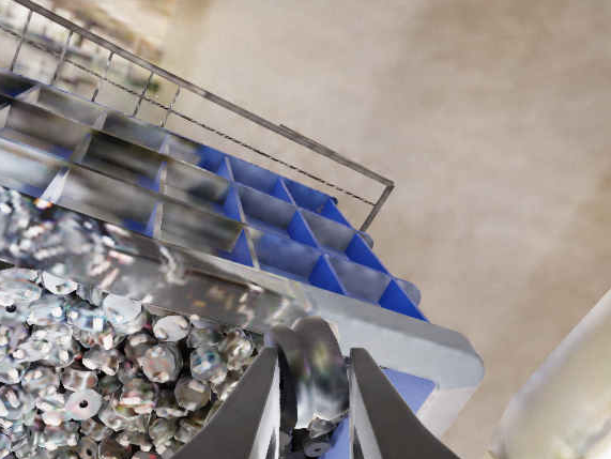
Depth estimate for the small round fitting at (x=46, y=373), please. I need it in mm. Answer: 319 mm
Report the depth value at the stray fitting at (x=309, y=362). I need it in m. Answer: 0.107 m
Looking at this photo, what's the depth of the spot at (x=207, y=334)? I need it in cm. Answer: 31.3 cm
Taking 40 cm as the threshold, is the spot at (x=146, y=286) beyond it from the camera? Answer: No
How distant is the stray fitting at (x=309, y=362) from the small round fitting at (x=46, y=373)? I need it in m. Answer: 0.265 m
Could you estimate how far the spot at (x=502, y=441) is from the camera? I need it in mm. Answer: 195 mm
